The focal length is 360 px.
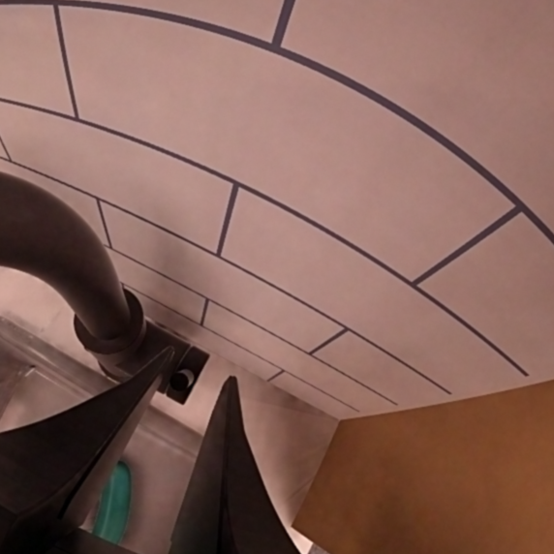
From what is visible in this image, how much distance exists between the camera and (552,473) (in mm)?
64

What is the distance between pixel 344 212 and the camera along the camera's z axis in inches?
3.10

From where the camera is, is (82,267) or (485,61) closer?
(485,61)

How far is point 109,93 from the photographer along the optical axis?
73 mm

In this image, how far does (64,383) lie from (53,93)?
228mm

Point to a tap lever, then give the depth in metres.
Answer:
(197,362), 0.158 metres

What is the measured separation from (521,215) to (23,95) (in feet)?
0.415

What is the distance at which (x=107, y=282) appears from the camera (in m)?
0.101

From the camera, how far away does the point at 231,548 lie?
0.168ft

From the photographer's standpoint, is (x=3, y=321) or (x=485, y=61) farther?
(x=3, y=321)

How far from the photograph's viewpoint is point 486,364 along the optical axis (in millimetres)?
96

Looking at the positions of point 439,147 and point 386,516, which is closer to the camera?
point 439,147

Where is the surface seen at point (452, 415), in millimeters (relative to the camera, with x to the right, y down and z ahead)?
(69, 49, 119)

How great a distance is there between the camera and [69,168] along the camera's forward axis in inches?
4.15

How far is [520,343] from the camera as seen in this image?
81 millimetres

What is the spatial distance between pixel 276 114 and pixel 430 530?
4.91 inches

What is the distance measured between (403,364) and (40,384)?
0.847 feet

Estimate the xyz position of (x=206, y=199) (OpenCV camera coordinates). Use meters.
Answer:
(-0.018, -0.022, 0.095)
